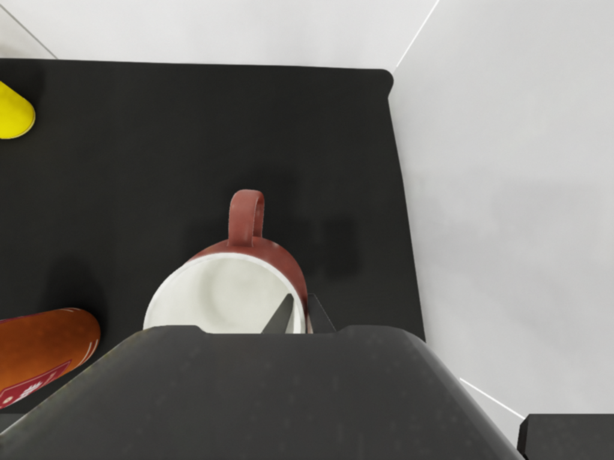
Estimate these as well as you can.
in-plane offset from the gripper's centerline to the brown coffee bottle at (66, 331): left by 7.5in and down by 2.3in
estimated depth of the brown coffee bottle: 7.4in
